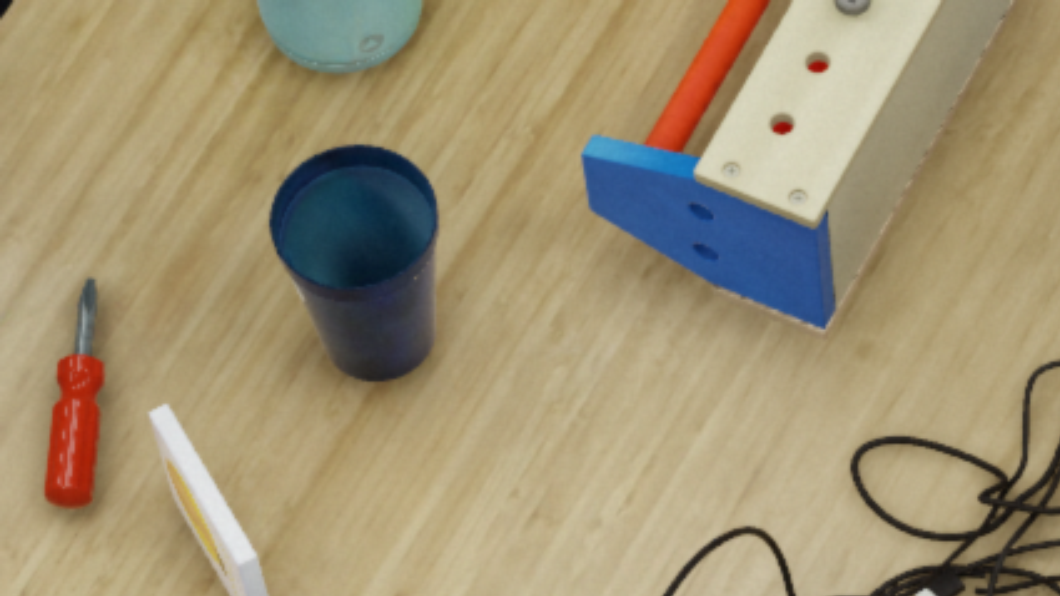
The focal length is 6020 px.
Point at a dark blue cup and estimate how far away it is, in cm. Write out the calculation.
Position in the image: (337, 208)
Edge pixels: (282, 263), (436, 263)
Size in pixels = 436 − 282 = 154 px
True size ≈ 8.0 cm
Depth = focal length × true size / size in pixels = 6020 × 8.0 / 154 = 312.7 cm
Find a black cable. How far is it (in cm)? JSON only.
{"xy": [921, 534], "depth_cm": 306.9}
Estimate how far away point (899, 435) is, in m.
3.10
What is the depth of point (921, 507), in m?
3.08
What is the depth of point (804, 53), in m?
3.06
